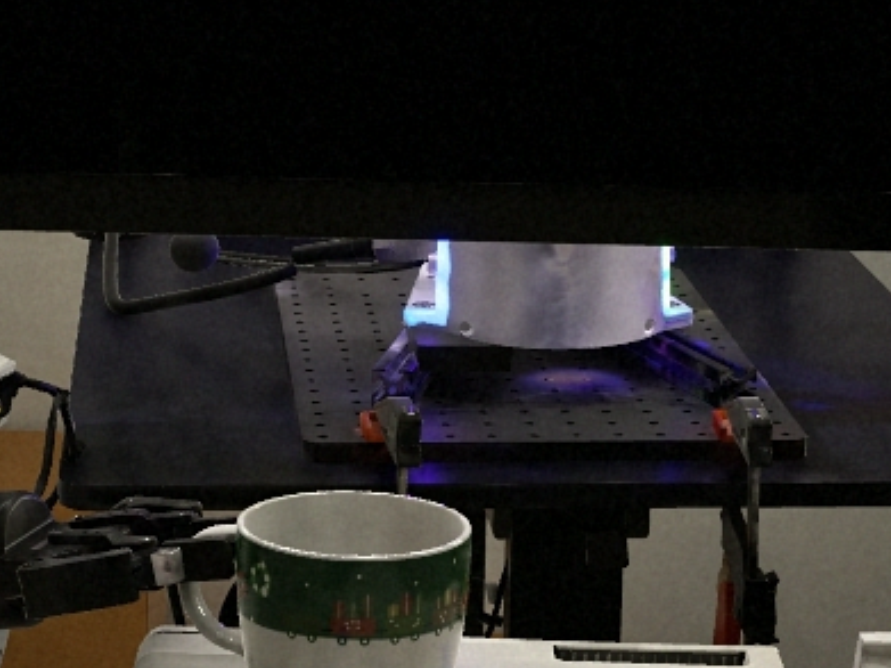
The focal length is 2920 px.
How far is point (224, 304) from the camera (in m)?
2.117
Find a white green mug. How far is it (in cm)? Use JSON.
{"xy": [352, 573], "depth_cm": 143.6}
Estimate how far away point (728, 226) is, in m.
0.783
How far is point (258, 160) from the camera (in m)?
0.781
